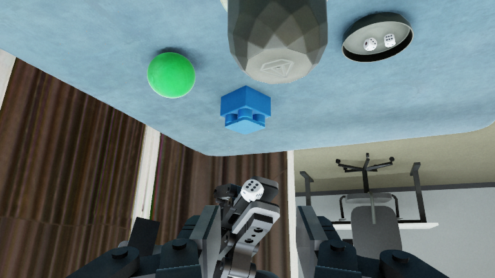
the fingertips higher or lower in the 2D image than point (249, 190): lower
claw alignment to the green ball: left 12 centimetres / up 8 centimetres
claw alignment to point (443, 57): right 26 centimetres / up 11 centimetres
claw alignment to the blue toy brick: left 1 centimetre / up 3 centimetres
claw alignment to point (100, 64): left 23 centimetres / up 10 centimetres
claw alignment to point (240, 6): left 1 centimetre / up 12 centimetres
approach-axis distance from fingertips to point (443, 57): 33 centimetres
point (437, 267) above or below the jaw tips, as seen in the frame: below
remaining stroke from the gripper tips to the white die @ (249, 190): 6 centimetres
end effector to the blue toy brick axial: 38 centimetres
